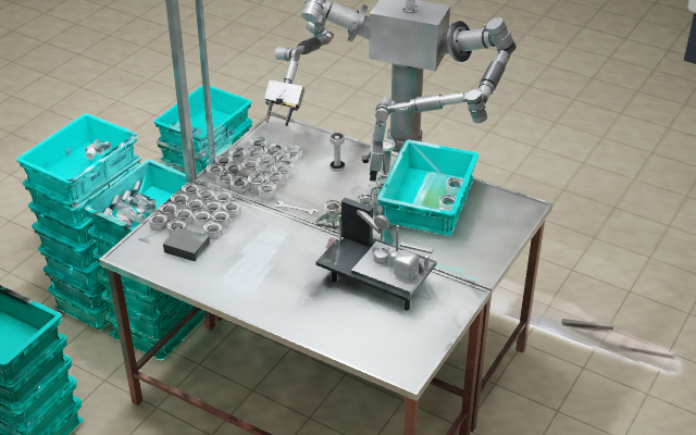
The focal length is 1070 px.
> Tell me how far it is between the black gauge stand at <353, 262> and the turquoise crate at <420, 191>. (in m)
0.61 m
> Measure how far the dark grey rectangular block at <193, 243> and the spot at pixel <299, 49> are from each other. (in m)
1.00 m
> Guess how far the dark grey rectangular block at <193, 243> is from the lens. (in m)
4.15 m
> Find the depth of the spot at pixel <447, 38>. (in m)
4.32 m
